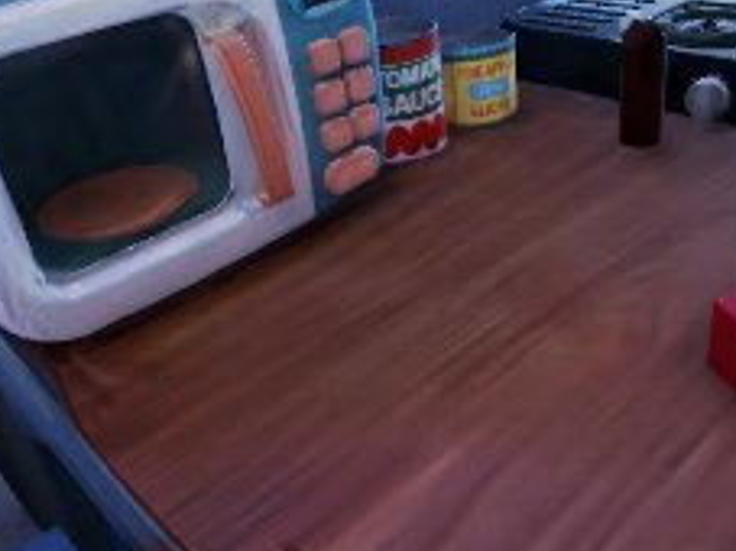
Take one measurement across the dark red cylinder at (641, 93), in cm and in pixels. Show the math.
Actual span ≈ 7.9 cm
Opposite edges: (638, 148), (646, 23)
Apparent span = √((646 − 638)² + (148 − 23)²) = 125 px
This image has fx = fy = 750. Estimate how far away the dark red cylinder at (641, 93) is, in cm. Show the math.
Depth = focal length × actual span / apparent span = 750 × 7.9 / 125 = 47.4 cm
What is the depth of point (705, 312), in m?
0.329
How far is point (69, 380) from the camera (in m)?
0.323
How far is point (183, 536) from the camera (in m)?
0.247
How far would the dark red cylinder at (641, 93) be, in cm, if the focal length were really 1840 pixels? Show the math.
Depth = focal length × actual span / apparent span = 1840 × 7.9 / 125 = 116.3 cm
